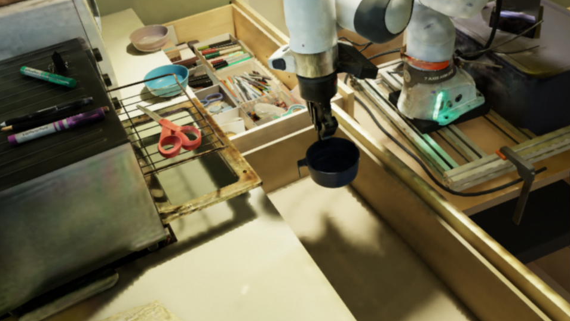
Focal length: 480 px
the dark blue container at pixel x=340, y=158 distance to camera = 1.019 m
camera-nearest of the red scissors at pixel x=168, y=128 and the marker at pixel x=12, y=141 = the marker
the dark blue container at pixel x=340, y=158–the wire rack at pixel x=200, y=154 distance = 0.327 m
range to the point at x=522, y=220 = 1.743 m
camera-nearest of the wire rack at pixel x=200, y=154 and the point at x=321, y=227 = the wire rack at pixel x=200, y=154
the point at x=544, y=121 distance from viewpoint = 1.200 m
